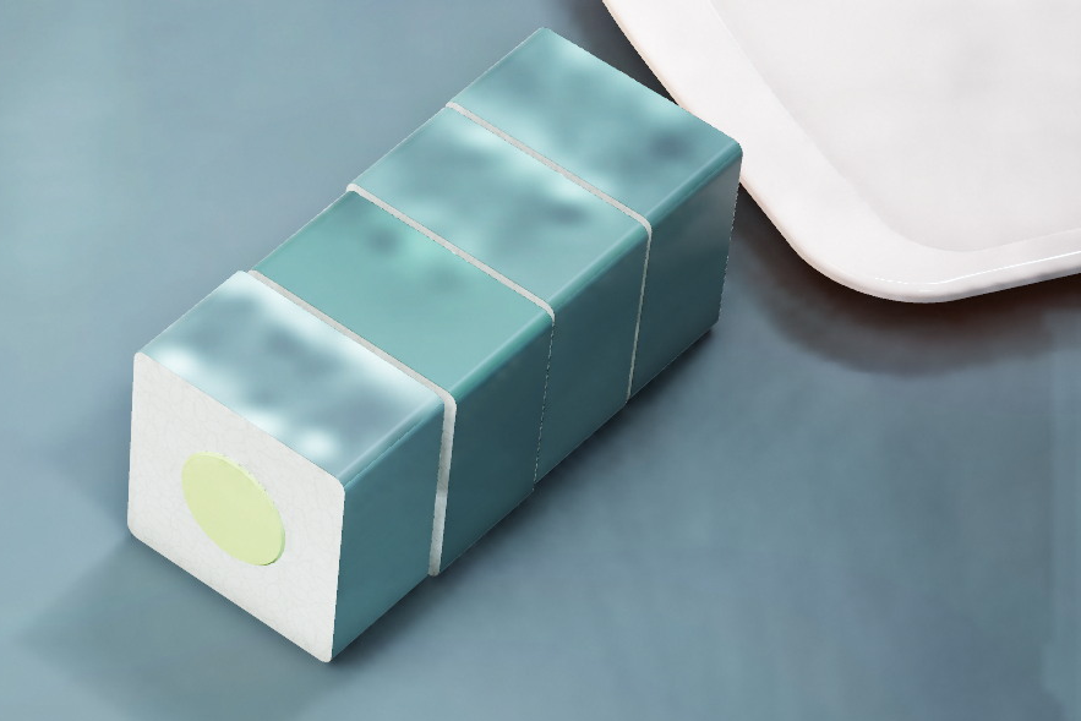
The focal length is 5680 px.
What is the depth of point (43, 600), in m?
0.777
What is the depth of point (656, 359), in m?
0.807
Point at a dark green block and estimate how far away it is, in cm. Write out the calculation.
Pixel: (288, 486)
Endpoints: (133, 363), (429, 560)
Span in the image = √((429 − 133)² + (560 − 363)²) = 356 px
Actual span ≈ 5.0 cm
Depth = focal length × actual span / span in the image = 5680 × 5.0 / 356 = 79.8 cm
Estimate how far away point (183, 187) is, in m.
0.833
